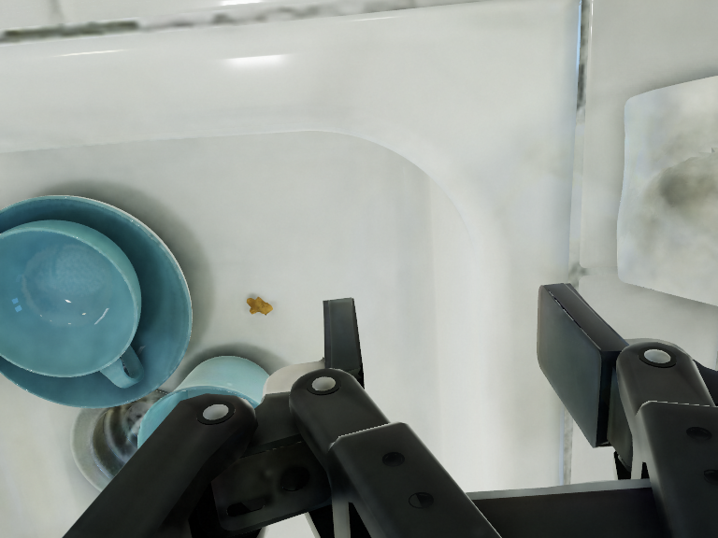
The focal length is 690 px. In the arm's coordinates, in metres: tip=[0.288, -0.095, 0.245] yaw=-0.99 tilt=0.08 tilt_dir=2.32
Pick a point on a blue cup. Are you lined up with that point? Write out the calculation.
Blue cup: pixel (48, 309)
Where the gripper would land: (399, 132)
Offset right in the picture ≈ -0.237 m
Offset up in the picture ≈ -0.106 m
Picture right, in the arm's axes = (cos(yaw), sin(yaw)) = (cos(-0.99), sin(-0.99)) = (0.549, -0.836)
Picture up, in the arm's axes = (-sin(yaw), cos(yaw)) = (0.836, 0.549)
Move = offset right × picture right + offset up × picture up = -0.237 × (0.549, -0.836) + (-0.106) × (0.836, 0.549) = (-0.219, 0.140) m
Target = tip + move = (0.288, -0.095) + (-0.219, 0.140) = (0.069, 0.045) m
Distance to move = √((-0.219)² + 0.140²) = 0.260 m
Lined up (within 0.02 m)? 0.260 ≥ 0.02, so no
